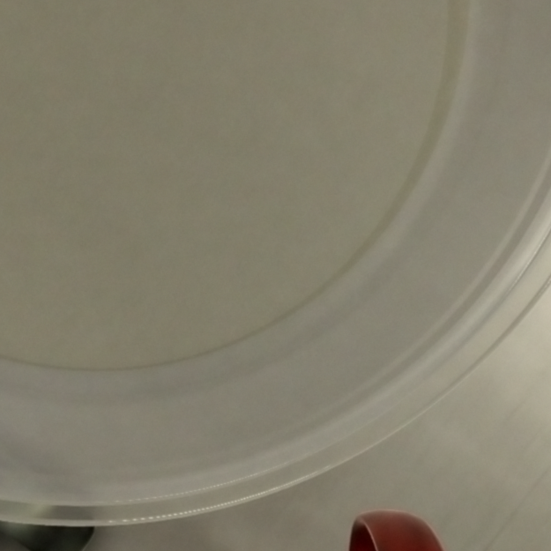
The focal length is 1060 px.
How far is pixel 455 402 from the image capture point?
1.084 ft

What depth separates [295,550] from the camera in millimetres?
327

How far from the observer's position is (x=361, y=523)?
0.186 m

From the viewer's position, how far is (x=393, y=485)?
0.329 meters

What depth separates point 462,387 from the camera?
13.01 inches

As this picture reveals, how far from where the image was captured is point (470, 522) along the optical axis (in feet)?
1.090

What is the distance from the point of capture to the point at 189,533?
0.323 metres

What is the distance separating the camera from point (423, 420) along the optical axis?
0.329 metres
